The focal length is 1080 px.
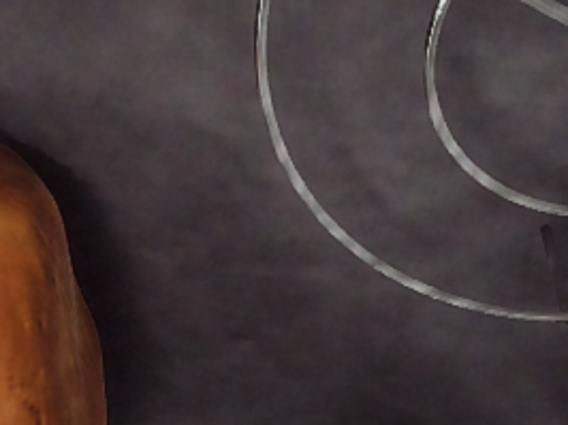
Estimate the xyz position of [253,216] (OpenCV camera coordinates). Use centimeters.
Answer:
(-0.6, 0.1, 22.0)

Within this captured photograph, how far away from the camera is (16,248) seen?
18.5 centimetres

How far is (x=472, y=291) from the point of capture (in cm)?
23.3

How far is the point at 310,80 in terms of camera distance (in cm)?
20.0

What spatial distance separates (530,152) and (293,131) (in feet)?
0.151

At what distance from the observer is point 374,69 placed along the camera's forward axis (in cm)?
19.8

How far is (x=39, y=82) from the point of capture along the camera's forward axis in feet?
0.659

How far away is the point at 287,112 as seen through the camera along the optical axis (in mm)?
204

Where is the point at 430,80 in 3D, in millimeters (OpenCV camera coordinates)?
(22, -20, 163)

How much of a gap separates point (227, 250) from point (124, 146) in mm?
33

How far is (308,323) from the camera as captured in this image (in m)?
0.240

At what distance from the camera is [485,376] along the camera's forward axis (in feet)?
0.821

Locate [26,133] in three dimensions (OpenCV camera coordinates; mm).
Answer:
(-49, -15, 208)

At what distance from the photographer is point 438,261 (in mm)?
227
